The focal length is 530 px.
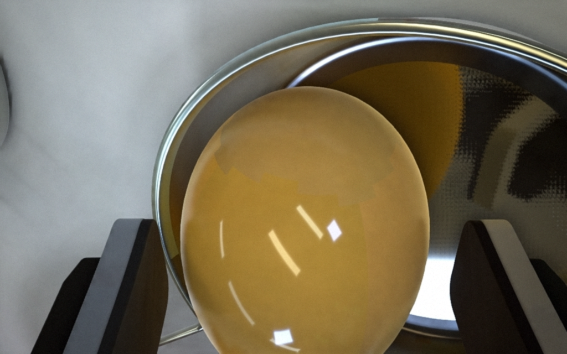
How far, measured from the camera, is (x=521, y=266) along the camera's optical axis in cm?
8.1

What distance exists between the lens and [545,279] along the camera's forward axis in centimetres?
8.5

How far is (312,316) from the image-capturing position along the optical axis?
0.077 m

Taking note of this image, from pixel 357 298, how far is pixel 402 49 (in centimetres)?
4.6

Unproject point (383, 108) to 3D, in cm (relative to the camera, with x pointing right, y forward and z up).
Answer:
(2.0, 10.3, 1.3)

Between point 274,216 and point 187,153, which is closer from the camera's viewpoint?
point 274,216

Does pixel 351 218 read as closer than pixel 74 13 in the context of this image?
Yes

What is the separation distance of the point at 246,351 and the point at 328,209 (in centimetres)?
3.0

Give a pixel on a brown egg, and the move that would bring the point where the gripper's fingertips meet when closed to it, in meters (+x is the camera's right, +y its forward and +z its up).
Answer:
(268, 277), offset (-0.007, -0.026, -0.003)

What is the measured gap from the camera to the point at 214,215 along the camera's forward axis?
0.079 meters

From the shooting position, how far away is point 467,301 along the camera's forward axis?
0.302 ft

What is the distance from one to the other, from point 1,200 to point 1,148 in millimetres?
25

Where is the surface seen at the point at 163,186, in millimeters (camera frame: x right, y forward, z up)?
(-23, 101, -2)

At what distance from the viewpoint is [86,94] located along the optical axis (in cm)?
13.4

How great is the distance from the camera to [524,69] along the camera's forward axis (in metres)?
0.089

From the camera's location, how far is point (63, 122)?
0.143 m

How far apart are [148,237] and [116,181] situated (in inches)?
2.63

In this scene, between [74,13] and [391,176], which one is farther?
[74,13]
